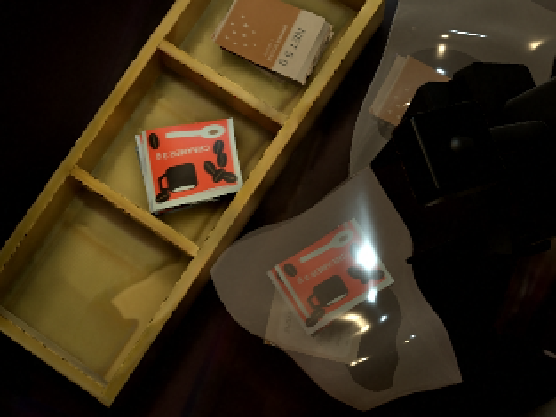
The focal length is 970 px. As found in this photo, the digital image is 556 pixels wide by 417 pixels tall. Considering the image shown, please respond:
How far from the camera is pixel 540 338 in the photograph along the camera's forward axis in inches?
54.78

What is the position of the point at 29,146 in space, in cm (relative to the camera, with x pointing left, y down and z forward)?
(18.4, -4.6, 71.2)

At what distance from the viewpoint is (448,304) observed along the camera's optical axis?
68.0 cm

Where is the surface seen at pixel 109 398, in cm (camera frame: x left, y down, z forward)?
(10.9, 12.2, 62.5)

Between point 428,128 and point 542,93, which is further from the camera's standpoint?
point 542,93

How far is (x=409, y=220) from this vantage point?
2.268ft

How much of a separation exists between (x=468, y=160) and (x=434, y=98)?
3.50 inches

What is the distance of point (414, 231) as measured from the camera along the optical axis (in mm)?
690

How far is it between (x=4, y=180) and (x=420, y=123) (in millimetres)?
366

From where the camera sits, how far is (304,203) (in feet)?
2.285

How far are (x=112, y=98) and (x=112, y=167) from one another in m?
0.056

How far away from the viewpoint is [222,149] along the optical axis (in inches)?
26.30

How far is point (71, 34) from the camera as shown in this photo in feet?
2.383

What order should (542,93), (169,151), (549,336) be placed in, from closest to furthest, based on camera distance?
(542,93) → (169,151) → (549,336)

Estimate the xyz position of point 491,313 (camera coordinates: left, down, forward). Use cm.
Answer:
(-14.7, 7.2, 67.8)

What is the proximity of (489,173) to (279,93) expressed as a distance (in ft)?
0.857

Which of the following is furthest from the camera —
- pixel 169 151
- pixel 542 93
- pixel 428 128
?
pixel 169 151

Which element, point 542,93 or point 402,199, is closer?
point 542,93

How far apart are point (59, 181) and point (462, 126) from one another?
300 millimetres

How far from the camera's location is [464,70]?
0.527m

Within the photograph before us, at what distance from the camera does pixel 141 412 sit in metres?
0.675

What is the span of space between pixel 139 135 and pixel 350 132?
0.152 meters
